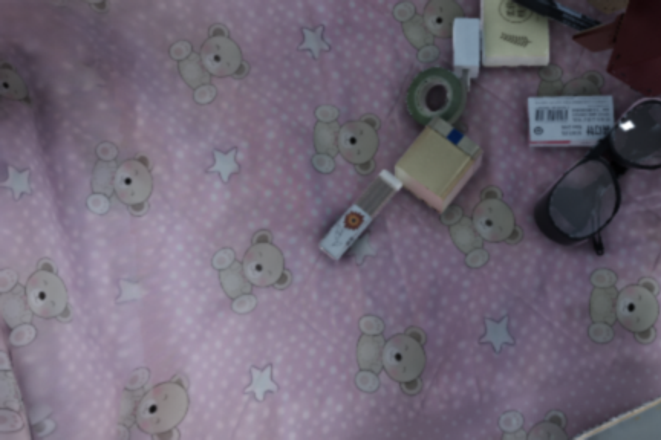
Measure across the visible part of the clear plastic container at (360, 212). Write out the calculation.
Physical size ≈ 7.6 cm
Edge pixels: (326, 253), (388, 181)
Size in pixels = √((388 − 326)² + (253 − 181)²) = 95 px
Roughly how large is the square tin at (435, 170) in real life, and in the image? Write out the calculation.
Physical size ≈ 5.3 cm
Edge pixels: (408, 149), (460, 189)
Size in pixels = √((460 − 408)² + (189 − 149)²) = 66 px
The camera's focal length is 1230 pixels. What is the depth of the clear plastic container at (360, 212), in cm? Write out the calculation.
Depth = focal length × physical size ÷ size in pixels = 1230 × 7.6 ÷ 95 = 98.4 cm
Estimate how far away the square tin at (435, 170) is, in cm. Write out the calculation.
Depth = focal length × physical size ÷ size in pixels = 1230 × 5.3 ÷ 66 = 98.8 cm
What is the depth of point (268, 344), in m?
0.961
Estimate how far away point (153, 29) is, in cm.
102.9
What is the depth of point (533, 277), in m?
0.970
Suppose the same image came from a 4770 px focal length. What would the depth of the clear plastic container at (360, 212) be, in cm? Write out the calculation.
Depth = focal length × physical size ÷ size in pixels = 4770 × 7.6 ÷ 95 = 381.6 cm
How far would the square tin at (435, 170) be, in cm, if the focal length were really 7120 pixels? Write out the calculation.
Depth = focal length × physical size ÷ size in pixels = 7120 × 5.3 ÷ 66 = 571.8 cm
